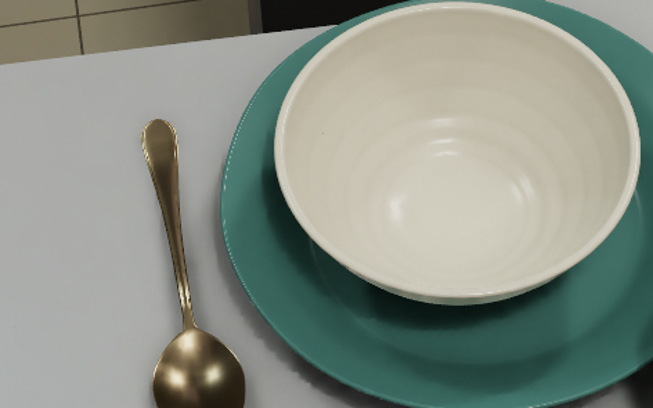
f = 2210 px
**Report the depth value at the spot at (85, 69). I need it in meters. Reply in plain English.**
About 1.151 m.

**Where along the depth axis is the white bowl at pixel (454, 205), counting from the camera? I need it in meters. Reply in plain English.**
I'd estimate 1.075 m.

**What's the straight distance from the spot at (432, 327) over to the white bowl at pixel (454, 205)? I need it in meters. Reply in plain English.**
Best guess: 0.066 m.

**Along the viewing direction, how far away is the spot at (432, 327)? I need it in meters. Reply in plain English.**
Roughly 1.047 m.

